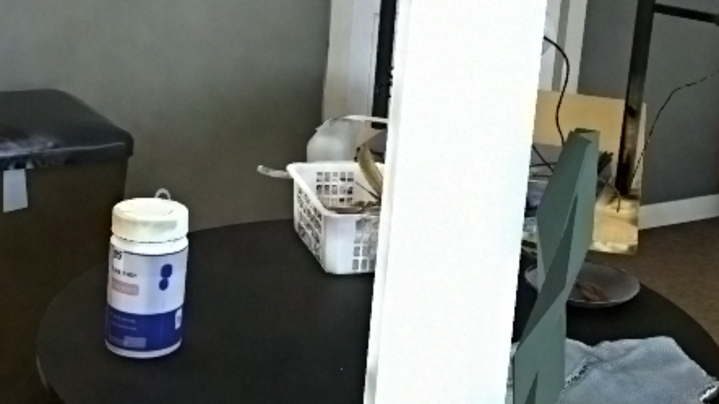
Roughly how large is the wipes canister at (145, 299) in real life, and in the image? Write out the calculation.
True size: about 17.5 cm
Edges: (143, 358), (148, 243)
Size in the image = sqrt((148 - 143)^2 + (358 - 243)^2) = 115 px
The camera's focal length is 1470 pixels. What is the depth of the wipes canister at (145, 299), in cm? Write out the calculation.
Depth = focal length * true size / size in the image = 1470 * 17.5 / 115 = 223.7 cm
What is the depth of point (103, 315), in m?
2.280
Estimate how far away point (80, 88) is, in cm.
385.9
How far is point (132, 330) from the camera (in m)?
2.134
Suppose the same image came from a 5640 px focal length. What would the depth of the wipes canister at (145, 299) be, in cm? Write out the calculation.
Depth = focal length * true size / size in the image = 5640 * 17.5 / 115 = 858.3 cm
